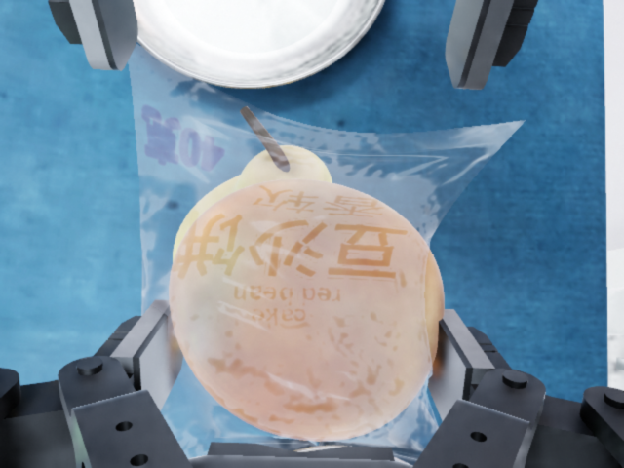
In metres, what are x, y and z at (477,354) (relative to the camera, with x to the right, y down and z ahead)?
(0.039, 0.028, 0.121)

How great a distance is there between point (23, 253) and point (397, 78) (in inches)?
7.72

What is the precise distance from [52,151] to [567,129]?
0.249 metres

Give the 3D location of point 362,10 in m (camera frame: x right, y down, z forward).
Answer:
(0.024, -0.108, 0.249)

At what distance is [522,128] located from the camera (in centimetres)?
25.1

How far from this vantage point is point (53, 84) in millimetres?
249

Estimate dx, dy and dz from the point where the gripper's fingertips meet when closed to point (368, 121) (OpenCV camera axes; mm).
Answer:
(29, -84, 96)

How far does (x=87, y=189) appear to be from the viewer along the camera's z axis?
0.801ft

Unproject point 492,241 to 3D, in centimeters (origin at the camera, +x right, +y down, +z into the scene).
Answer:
(8.6, 0.3, 24.5)

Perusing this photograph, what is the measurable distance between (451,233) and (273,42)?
0.414ft

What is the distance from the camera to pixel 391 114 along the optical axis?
250mm

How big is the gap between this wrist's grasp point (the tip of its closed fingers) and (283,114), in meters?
0.130

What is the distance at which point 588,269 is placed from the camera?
0.802ft

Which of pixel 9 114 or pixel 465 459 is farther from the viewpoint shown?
pixel 9 114

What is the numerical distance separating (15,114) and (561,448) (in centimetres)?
26.0

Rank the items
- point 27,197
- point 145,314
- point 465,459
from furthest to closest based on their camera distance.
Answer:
point 27,197 → point 145,314 → point 465,459

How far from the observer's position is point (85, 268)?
240mm

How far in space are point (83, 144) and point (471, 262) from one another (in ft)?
0.633

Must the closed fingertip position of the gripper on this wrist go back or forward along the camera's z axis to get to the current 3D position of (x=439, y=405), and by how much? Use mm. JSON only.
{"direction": "back", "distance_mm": 19}

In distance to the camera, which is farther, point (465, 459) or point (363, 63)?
point (363, 63)

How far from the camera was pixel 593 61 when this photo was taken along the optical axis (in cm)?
25.5

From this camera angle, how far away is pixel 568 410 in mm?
106

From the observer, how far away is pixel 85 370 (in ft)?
0.339

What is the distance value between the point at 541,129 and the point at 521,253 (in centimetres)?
6.2

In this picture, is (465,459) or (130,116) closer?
(465,459)

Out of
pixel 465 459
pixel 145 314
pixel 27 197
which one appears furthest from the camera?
pixel 27 197

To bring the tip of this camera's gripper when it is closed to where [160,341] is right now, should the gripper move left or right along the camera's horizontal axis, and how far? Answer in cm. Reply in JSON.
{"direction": "left", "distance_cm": 3.6}
